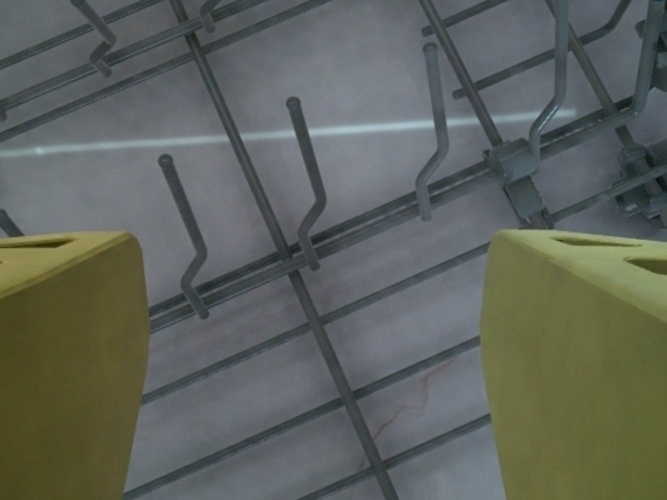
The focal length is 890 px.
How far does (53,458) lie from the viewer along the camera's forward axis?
62 millimetres

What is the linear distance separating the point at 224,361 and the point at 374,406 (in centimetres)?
6.6

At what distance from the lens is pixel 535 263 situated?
2.78 inches

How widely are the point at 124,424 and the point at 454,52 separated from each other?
0.28 metres

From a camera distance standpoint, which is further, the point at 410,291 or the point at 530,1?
the point at 530,1

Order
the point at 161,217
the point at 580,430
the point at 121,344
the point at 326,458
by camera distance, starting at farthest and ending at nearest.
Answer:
the point at 161,217, the point at 326,458, the point at 121,344, the point at 580,430

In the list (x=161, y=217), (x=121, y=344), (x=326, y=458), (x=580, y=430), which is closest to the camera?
(x=580, y=430)

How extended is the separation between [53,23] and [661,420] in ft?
1.27

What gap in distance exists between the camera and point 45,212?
370 millimetres

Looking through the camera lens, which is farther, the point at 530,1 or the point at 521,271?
the point at 530,1

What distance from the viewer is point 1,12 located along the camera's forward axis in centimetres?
39.2

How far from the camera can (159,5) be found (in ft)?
1.27

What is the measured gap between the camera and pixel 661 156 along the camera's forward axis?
329mm

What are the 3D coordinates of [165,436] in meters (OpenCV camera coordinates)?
(-0.066, 0.073, 0.347)

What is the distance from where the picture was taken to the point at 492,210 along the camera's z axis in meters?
0.36

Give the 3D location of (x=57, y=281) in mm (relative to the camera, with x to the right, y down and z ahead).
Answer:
(-19, 2, 61)

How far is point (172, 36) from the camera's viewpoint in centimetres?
33.7

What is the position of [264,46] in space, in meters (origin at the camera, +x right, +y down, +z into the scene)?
(-0.030, -0.088, 0.381)

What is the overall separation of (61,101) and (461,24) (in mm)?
175

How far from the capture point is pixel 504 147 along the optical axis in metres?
0.32

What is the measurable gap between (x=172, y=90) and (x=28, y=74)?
0.06 metres

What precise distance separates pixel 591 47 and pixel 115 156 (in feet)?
0.68

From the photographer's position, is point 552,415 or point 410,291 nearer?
point 552,415
